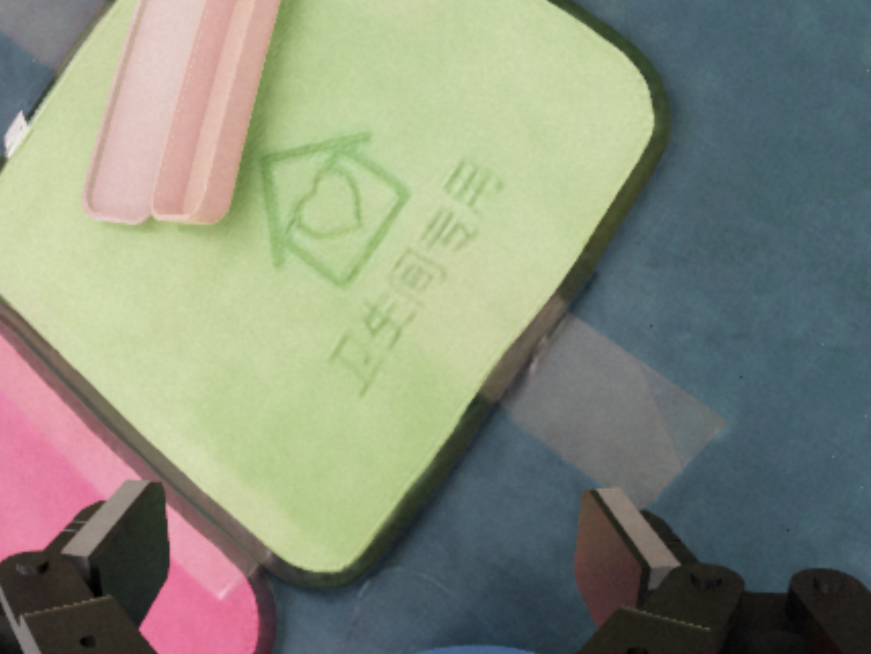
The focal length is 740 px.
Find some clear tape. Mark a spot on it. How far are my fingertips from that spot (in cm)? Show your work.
Where the fingertips would meet: pixel (372, 524), depth: about 14.5 cm
Clear tape: pixel (620, 409), depth: about 29.9 cm
Forward = object depth - fingertip depth = 29.9 - 14.5 = 15.4 cm
Right of the fingertips: about 9.8 cm
Down from the fingertips: about 0.7 cm
Total distance = sqrt(forward^2 + right^2 + down^2) = sqrt(15.4^2 + 9.8^2 + 0.7^2) = 18.3 cm
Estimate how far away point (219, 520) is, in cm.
32.0
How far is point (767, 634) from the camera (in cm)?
8.8
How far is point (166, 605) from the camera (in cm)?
31.8
